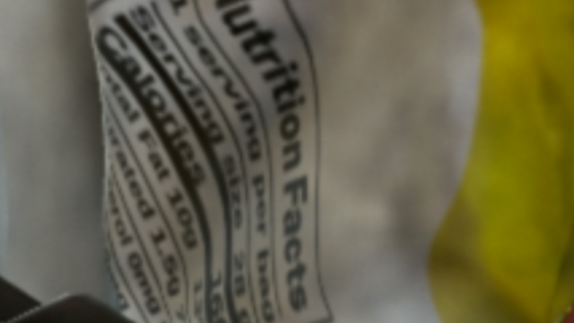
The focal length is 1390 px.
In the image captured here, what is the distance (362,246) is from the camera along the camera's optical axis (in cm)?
13.4

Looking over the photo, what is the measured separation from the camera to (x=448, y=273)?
0.121 m

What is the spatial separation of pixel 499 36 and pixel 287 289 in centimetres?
4.1

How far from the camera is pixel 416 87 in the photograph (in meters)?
0.130

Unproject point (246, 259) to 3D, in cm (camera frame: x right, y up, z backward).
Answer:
(-0.5, -1.1, -15.9)

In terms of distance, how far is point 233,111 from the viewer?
162 mm

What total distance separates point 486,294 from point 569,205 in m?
0.010

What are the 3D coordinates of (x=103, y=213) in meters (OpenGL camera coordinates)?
(-0.024, -0.007, -0.183)

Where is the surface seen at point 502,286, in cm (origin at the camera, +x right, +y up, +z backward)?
(1.8, -1.0, -11.6)

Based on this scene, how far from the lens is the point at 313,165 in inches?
5.86

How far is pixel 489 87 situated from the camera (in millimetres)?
123

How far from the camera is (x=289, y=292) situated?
0.493 ft

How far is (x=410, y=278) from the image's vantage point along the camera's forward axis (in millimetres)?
126

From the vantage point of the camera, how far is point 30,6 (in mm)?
187
